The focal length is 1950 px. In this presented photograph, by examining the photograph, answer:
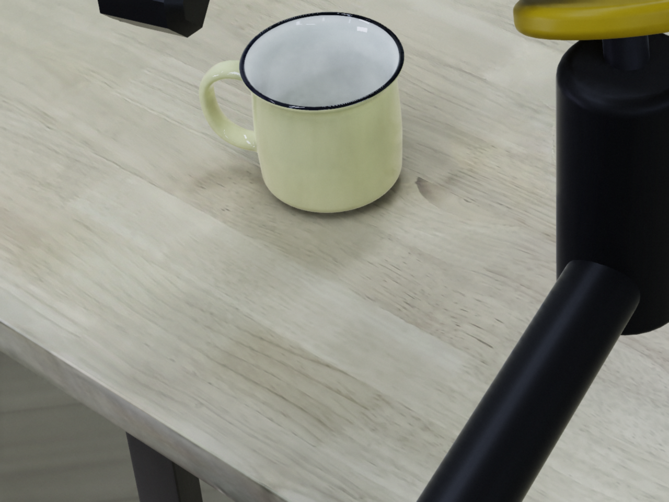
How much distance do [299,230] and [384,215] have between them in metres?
0.051

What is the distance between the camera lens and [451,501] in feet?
1.316

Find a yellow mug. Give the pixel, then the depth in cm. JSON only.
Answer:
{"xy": [356, 152], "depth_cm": 112.2}

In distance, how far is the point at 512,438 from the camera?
1.355 ft

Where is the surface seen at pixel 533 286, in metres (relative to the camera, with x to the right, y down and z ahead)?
(0.112, 0.020, 1.096)

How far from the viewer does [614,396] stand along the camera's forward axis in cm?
102.7

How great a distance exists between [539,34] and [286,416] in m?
0.637

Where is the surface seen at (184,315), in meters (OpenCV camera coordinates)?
(-0.085, 0.036, 1.100)

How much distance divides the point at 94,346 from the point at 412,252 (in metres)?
0.190

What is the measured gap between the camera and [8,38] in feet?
4.335

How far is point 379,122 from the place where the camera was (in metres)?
1.120

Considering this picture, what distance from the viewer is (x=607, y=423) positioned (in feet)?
3.321

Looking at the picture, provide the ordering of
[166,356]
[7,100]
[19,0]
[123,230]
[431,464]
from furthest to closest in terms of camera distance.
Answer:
[19,0] > [7,100] > [123,230] > [166,356] > [431,464]

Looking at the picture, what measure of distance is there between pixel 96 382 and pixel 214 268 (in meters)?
0.106

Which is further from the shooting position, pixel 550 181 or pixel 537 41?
pixel 537 41

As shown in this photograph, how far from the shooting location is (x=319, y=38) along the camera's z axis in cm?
116.7

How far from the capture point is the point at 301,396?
104.4 cm

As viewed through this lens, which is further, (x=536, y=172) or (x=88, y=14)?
(x=88, y=14)
